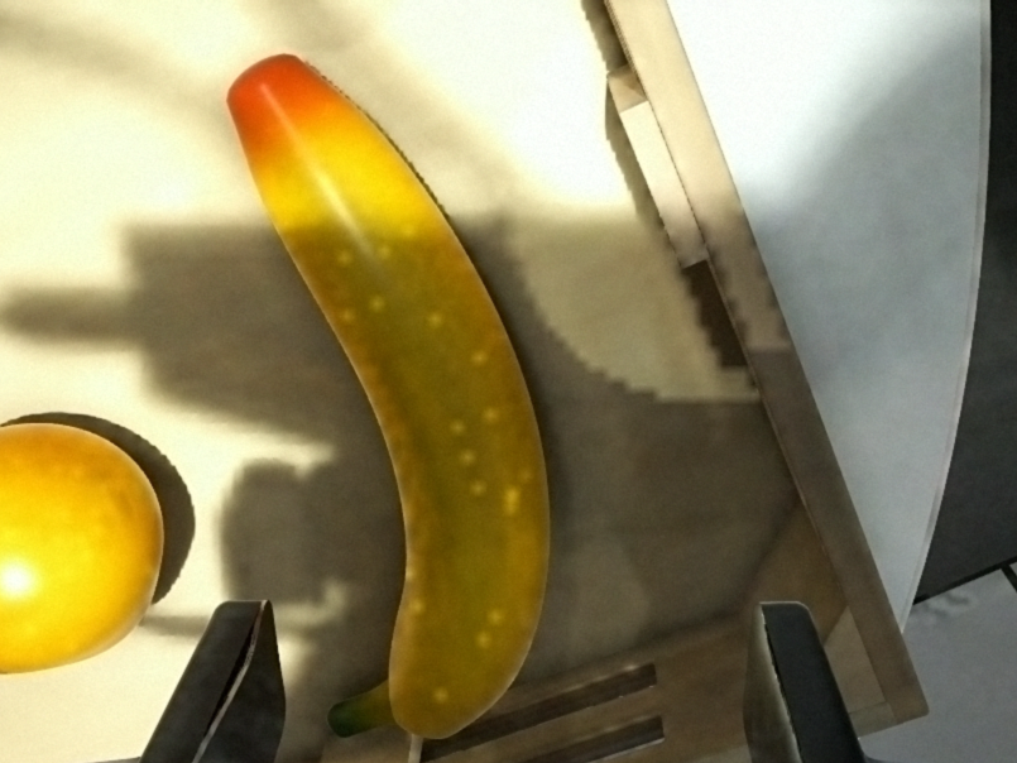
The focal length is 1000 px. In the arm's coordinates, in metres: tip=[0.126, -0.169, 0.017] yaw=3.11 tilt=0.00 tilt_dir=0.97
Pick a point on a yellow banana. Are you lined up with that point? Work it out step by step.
Yellow banana: pixel (473, 388)
Going straight down, the gripper lands at: (530, 339)
Error right in the image: about -0.011 m
Error up in the image: about 0.001 m
Image right, in the arm's axes = (cos(yaw), sin(yaw)) = (cos(3.11), sin(3.11)) = (-1.000, 0.032)
Image up, in the arm's axes = (-sin(yaw), cos(yaw)) = (-0.032, -1.000)
Move = error right * image right + error up * image up = -0.011 * (-1.000, 0.032) + 0.001 * (-0.032, -1.000) = (0.011, -0.001) m
New position = tip + move = (0.126, -0.169) + (0.011, -0.001) = (0.137, -0.170) m
Distance to move = sqrt(0.011^2 + (-0.001)^2) = 0.011 m
Lined up (within 0.02 m)? 0.011 < 0.02, so yes
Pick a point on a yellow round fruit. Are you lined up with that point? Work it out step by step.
Yellow round fruit: pixel (37, 570)
Going straight down, the gripper lands at: (530, 339)
Error right in the image: about -0.103 m
Error up in the image: about -0.033 m
Image right, in the arm's axes = (cos(yaw), sin(yaw)) = (cos(3.11), sin(3.11)) = (-1.000, 0.032)
Image up, in the arm's axes = (-sin(yaw), cos(yaw)) = (-0.032, -1.000)
Move = error right * image right + error up * image up = -0.103 * (-1.000, 0.032) + (-0.033) * (-0.032, -1.000) = (0.104, 0.030) m
New position = tip + move = (0.126, -0.169) + (0.104, 0.030) = (0.230, -0.139) m
Distance to move = sqrt(0.104^2 + 0.030^2) = 0.108 m
Lined up (within 0.02 m)? 0.108 >= 0.02, so no
